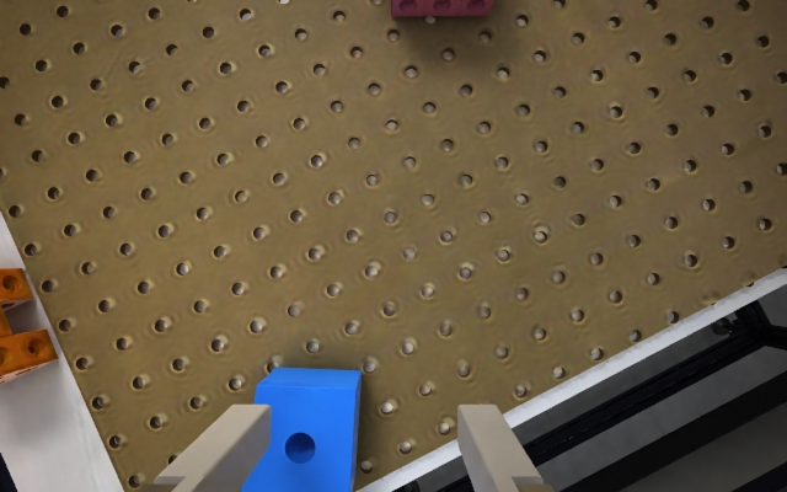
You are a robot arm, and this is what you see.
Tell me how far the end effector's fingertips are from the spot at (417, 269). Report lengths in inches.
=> about 3.8 inches
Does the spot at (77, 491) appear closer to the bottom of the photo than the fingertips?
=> yes
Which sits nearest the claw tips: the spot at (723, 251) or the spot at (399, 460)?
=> the spot at (399, 460)
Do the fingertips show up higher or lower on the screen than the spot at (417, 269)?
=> lower
